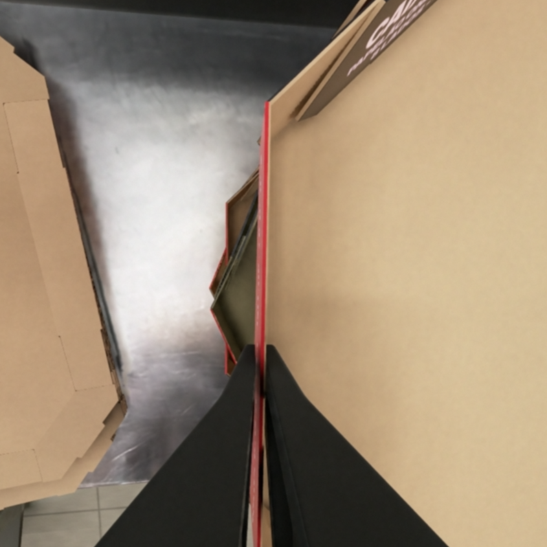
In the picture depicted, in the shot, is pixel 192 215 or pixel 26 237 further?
pixel 192 215

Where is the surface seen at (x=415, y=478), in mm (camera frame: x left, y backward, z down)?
(-66, -144, 96)

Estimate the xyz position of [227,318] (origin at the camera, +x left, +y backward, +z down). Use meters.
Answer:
(0.039, -0.257, 0.038)

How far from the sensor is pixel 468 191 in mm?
136

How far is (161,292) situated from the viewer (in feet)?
1.077

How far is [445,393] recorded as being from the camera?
0.143 m

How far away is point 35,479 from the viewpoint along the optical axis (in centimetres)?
27.8

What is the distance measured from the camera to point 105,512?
1206mm

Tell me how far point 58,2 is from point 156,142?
0.141m

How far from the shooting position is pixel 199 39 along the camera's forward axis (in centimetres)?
31.6

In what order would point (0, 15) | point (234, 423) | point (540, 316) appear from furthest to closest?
point (0, 15)
point (540, 316)
point (234, 423)

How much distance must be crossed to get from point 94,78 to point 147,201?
122 millimetres

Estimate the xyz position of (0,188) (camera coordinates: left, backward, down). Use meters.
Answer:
(0.231, -0.255, -0.071)

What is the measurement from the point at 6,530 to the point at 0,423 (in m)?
1.334

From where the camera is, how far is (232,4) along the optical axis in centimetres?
29.9

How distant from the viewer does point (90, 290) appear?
0.897 ft

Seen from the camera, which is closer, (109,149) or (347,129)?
(347,129)

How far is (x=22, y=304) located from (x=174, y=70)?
263mm

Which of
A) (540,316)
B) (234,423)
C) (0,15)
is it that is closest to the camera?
(234,423)

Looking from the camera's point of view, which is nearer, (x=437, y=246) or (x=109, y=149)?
(x=437, y=246)

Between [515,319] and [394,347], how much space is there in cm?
5.7

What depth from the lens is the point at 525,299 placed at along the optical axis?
5.70 inches

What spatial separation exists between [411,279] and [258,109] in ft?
0.883
